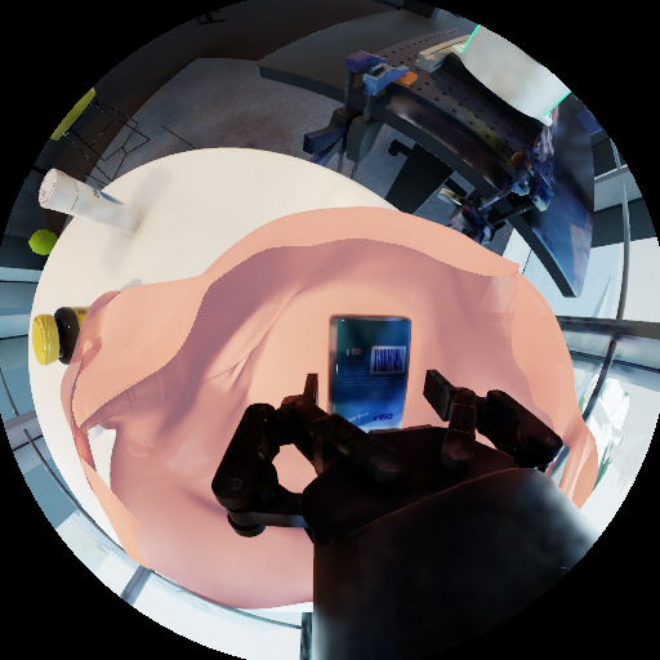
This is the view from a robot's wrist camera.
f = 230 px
Move the jaws to point at pixel column 242, row 232: how far each way?
A: left 10.3 cm, up 11.3 cm B: left 10.3 cm, down 11.3 cm C: right 10.3 cm, up 11.3 cm D: right 10.3 cm, down 11.3 cm
=> A
Which of pixel column 428, row 111 and pixel column 210, row 165 is closer to the fingertips of the robot arm?
A: pixel column 428, row 111 B: pixel column 210, row 165
=> B
How far in front of the tool tip does pixel column 242, row 232 sit along the gripper's pointing direction, ignoring sideways offset?
A: 4.1 cm B: 8.4 cm
=> A
